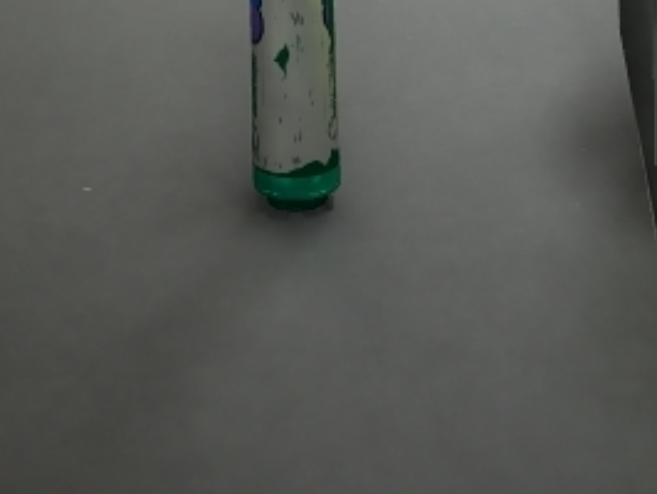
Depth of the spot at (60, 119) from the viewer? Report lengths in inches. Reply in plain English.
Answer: About 23.3 inches from the camera.
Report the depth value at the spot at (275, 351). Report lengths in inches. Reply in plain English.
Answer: About 18.9 inches from the camera.
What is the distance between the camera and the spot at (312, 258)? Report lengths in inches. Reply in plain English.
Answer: That's 20.4 inches.
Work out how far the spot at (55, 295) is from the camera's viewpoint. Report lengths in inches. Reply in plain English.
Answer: The depth is 19.9 inches.
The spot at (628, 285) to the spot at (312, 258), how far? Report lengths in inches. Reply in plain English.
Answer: ~2.7 inches
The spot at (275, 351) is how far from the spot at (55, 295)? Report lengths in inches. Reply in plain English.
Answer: Roughly 2.1 inches.
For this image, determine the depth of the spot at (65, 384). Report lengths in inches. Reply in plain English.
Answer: Looks like 18.5 inches.
